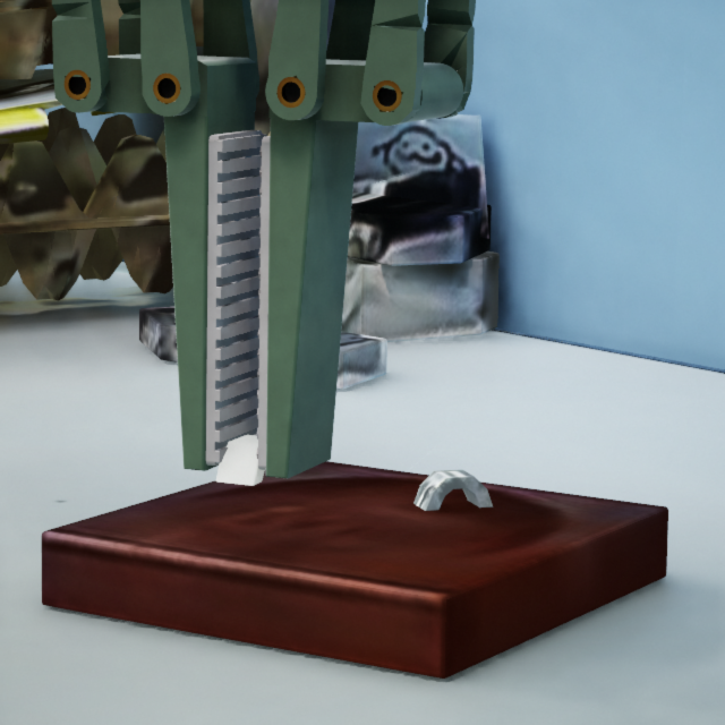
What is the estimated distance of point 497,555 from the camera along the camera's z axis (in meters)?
0.515

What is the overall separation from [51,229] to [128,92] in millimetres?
463

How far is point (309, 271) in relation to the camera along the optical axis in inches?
19.36

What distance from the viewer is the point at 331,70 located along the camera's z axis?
48.0cm

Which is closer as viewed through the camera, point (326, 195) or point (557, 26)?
point (326, 195)

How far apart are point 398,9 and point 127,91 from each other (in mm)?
62

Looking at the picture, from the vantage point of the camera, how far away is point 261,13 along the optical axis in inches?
42.22

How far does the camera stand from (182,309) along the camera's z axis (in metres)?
0.500

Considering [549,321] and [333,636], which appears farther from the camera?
[549,321]

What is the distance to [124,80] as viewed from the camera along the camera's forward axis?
0.497 metres

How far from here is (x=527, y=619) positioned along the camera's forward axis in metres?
0.510

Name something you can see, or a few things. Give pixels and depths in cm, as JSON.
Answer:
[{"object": "brown wooden block", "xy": [344, 581], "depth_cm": 49.3}]

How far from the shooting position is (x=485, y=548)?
52.1cm

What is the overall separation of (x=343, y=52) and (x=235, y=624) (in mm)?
119

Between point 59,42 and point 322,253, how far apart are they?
68mm

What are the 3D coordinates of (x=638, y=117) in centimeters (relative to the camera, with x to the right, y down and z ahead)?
(10.0, -8.9, 89.2)

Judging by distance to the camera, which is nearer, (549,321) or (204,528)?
(204,528)

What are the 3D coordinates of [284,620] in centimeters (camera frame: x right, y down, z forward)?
(-1.6, 5.2, 50.1)
